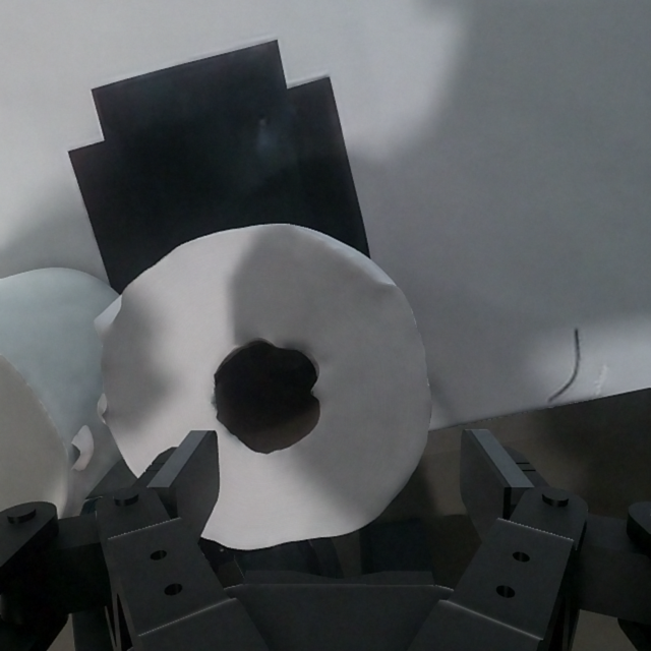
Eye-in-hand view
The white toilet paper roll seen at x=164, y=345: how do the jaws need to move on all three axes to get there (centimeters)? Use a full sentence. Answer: The fingertips need to go 6.7 centimeters left, 2.4 centimeters up and 4.6 centimeters forward.
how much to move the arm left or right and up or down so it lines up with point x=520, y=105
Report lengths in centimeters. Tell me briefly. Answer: Go 9.7 centimeters right and 13.6 centimeters up.
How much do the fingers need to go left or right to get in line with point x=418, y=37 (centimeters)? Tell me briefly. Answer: Should be 4.2 centimeters right.
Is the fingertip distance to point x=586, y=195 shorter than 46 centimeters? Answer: Yes.
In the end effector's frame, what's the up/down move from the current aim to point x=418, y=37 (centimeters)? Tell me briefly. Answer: About 17.0 centimeters up.
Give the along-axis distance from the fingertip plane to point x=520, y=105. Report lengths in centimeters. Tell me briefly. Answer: About 14.8 centimeters along the axis.
